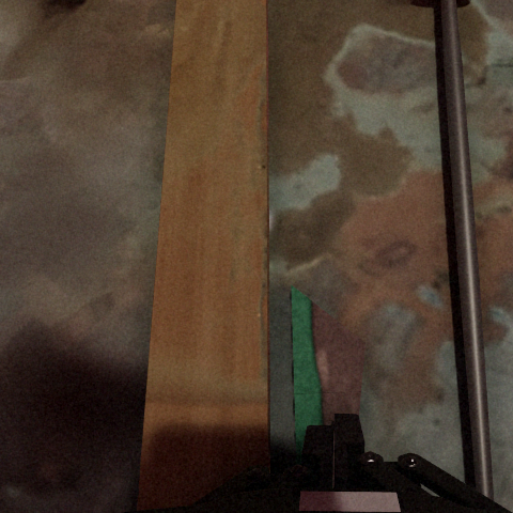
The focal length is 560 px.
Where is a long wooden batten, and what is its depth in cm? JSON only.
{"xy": [216, 87], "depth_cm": 21.3}
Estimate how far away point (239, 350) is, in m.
0.17
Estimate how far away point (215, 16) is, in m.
0.23
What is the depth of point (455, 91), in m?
0.21
